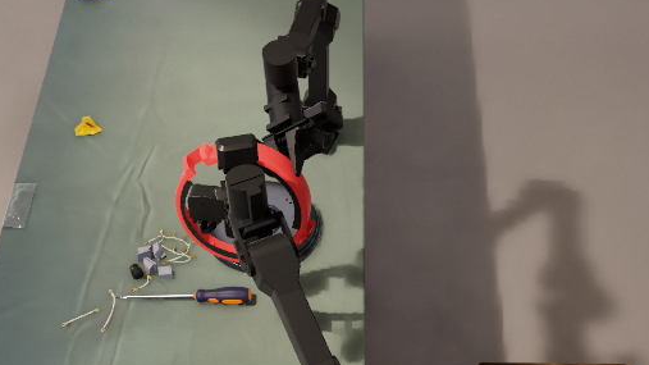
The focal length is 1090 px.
| the clear plastic wrap at (13, 215) depth (from camera) | 2.28 meters |
| the red plastic ring at (272, 158) observed depth | 1.77 meters |
| camera range to the spot at pixel (344, 357) | 2.06 meters |
